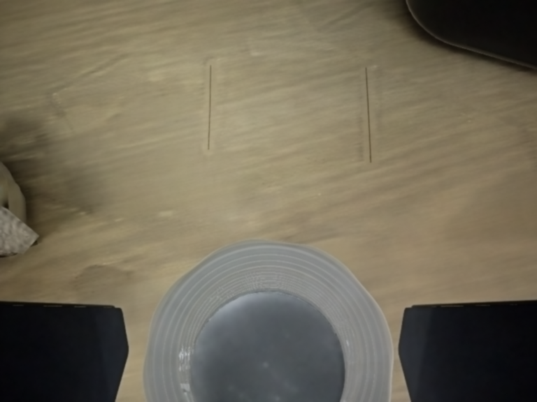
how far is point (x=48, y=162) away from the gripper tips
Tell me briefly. My estimate: 0.236 metres.
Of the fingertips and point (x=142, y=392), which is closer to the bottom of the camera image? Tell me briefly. Point (x=142, y=392) is nearer the bottom of the camera image than the fingertips.
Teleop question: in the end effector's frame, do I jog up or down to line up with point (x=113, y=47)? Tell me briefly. Shift down.
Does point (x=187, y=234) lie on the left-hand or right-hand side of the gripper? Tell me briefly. Pretty sure it's left.
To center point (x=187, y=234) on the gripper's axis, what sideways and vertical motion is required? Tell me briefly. Go 0.042 metres to the left and 0.091 metres down.
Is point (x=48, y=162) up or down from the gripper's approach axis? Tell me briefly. You'd move down.
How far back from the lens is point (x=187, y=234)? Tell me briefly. Around 0.299 metres.
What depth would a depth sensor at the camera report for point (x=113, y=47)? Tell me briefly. 0.326 metres, roughly.
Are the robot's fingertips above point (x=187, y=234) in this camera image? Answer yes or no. No.
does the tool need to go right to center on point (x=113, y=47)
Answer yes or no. no
